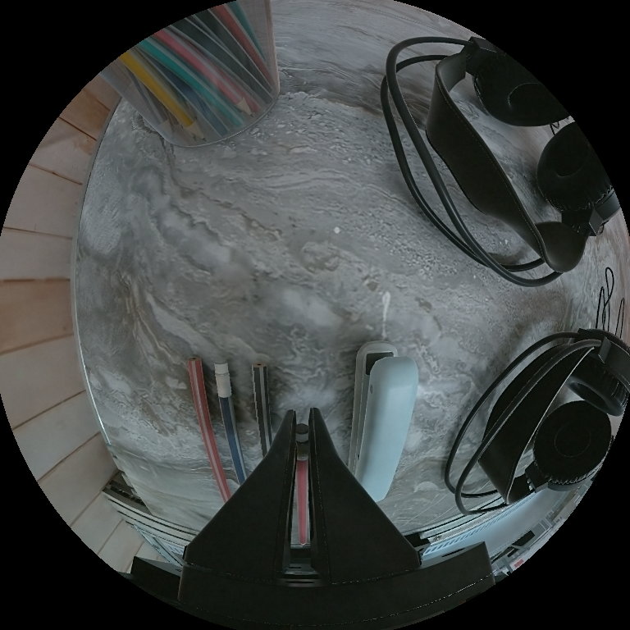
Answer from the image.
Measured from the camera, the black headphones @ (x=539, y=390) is 8.6 cm away.
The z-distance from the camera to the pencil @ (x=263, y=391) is 10.9 cm.
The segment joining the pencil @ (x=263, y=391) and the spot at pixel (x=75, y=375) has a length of 26.8 cm.
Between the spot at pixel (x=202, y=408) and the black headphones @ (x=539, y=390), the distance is 21.0 cm.
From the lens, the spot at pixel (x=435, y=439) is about 12.7 cm away.
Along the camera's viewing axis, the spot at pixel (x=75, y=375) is 15.1 cm out.
